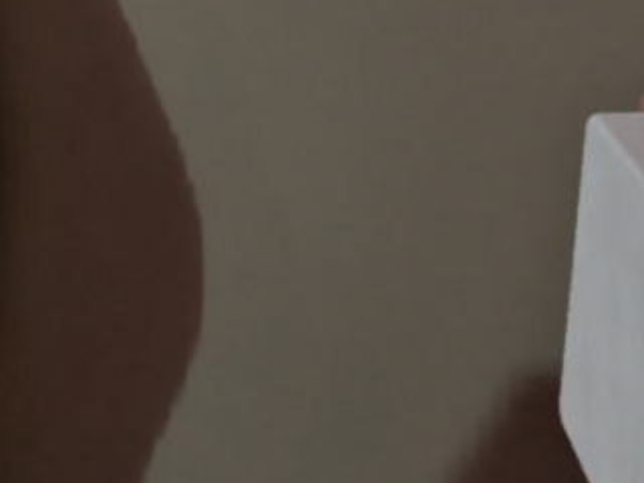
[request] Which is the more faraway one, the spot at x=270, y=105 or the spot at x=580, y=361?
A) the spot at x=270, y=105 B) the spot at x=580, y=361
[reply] A) the spot at x=270, y=105
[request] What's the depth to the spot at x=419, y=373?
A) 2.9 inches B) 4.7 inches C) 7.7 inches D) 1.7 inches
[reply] B) 4.7 inches
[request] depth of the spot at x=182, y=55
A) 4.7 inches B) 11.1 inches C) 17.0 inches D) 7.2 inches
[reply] A) 4.7 inches
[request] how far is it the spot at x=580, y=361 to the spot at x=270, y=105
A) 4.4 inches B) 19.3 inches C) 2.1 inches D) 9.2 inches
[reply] C) 2.1 inches
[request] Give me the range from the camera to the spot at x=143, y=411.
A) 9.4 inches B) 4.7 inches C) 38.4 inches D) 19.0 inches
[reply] B) 4.7 inches
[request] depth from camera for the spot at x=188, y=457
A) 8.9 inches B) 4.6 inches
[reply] B) 4.6 inches
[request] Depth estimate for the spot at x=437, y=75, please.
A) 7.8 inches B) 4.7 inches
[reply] B) 4.7 inches
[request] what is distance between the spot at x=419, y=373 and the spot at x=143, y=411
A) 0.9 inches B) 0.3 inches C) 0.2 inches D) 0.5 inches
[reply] A) 0.9 inches
